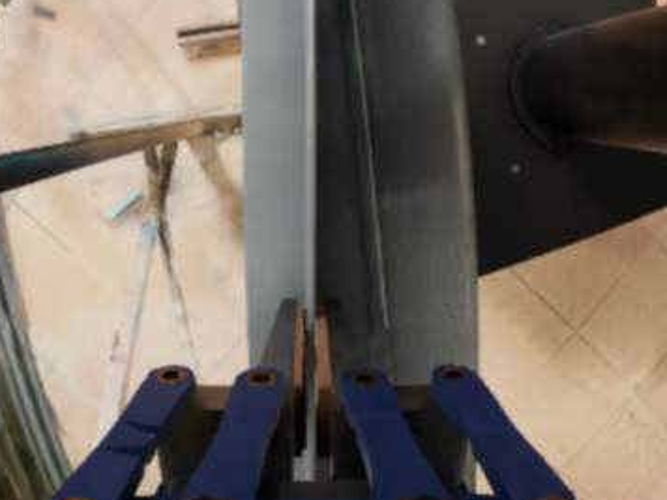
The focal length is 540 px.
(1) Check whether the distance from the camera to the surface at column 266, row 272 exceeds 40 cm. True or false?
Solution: false
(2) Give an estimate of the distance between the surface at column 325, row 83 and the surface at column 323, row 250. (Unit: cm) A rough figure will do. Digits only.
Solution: 5
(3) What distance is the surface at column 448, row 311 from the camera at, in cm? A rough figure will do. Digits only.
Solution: 17
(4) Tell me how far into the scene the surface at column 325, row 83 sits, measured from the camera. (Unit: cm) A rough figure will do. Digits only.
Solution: 16
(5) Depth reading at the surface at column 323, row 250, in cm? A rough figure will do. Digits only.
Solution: 17
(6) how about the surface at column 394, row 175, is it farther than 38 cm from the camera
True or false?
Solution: false
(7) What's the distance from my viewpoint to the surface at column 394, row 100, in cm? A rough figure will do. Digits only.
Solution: 16
